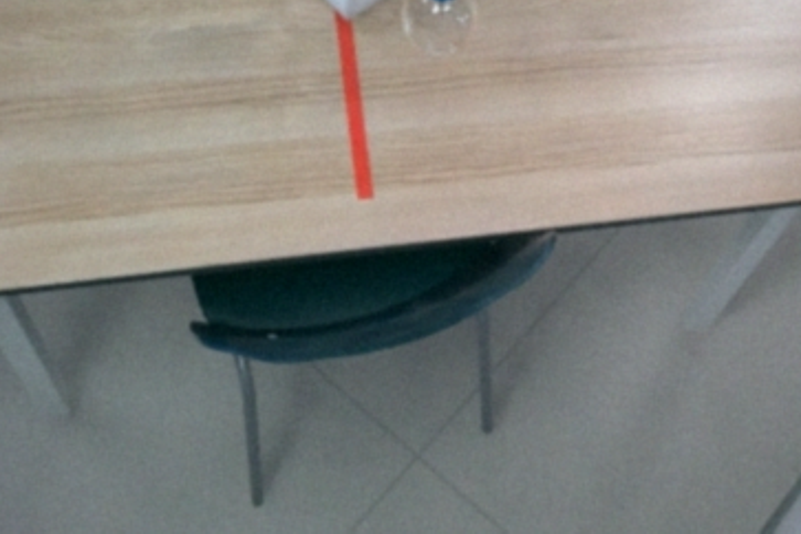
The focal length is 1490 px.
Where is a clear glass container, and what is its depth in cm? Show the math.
Location: (444, 25)
Opposite edges: (402, 15), (476, 15)
Span in pixels = 476 − 402 = 74 px
Actual span ≈ 9.3 cm
Depth = focal length × actual span ÷ span in pixels = 1490 × 9.3 ÷ 74 = 187.3 cm
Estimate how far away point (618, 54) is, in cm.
197.4
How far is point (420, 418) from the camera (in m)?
2.446
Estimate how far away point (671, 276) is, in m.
2.632
